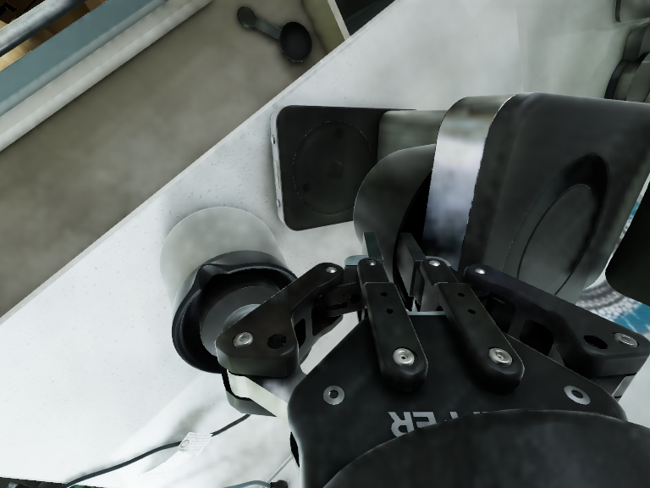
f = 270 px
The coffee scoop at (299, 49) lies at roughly 19.8 in from the camera.
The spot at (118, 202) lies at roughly 18.9 in from the camera.
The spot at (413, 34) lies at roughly 17.0 in from the camera.
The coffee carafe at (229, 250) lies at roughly 11.5 in from the camera.
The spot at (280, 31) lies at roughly 18.7 in from the camera.
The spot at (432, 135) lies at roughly 13.1 in from the camera.
